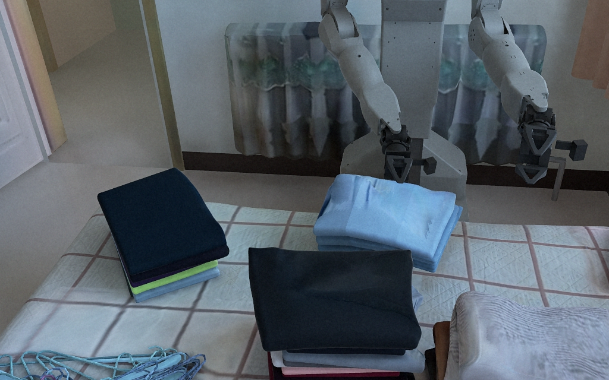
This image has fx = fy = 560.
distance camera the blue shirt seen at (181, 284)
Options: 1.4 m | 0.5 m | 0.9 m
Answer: 1.4 m
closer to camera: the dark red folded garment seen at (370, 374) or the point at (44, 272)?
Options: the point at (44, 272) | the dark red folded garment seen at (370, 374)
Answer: the dark red folded garment seen at (370, 374)
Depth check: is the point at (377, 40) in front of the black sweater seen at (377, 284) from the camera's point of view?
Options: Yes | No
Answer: No
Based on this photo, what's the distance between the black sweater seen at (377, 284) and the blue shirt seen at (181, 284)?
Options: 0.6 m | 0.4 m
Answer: 0.6 m
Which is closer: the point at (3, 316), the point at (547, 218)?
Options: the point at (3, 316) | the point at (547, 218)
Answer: the point at (3, 316)
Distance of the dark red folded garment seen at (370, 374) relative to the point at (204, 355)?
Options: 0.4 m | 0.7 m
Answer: 0.4 m
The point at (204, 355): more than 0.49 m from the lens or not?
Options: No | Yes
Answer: Yes
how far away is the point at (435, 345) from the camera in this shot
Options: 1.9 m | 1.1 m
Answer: 1.1 m
